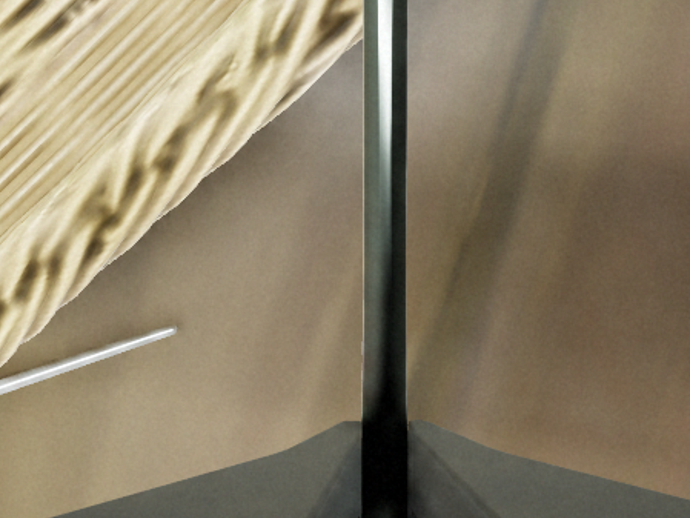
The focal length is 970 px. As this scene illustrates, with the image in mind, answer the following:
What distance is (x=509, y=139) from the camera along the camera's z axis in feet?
0.75

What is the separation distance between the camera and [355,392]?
24.6 cm

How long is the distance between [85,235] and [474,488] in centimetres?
10.0

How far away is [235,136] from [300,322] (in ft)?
0.29

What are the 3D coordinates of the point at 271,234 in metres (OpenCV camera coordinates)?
(-0.018, -0.006, 0.231)

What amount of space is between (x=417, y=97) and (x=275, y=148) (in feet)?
0.11

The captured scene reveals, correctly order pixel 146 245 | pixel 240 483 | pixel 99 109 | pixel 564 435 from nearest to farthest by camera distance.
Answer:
pixel 240 483, pixel 99 109, pixel 146 245, pixel 564 435

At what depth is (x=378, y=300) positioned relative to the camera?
0.12 m

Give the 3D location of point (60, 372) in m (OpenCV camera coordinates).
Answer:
(-0.068, 0.027, 0.234)

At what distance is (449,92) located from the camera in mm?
223

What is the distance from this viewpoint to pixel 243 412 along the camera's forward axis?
24.6 cm

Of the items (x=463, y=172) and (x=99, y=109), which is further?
(x=463, y=172)

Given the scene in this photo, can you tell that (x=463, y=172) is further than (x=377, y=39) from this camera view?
Yes

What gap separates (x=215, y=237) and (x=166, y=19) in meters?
0.05

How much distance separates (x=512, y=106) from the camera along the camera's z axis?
0.23 metres

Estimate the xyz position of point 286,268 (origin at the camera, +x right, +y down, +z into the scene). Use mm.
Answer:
(-14, 2, 234)

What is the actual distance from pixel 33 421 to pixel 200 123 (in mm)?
121

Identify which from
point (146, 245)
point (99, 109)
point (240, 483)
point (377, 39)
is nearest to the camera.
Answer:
point (240, 483)

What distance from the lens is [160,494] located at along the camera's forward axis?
0.07 m

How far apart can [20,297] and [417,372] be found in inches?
4.48

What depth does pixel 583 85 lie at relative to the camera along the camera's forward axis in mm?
225

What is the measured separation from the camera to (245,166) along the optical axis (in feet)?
0.74

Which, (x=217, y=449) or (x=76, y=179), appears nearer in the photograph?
(x=76, y=179)
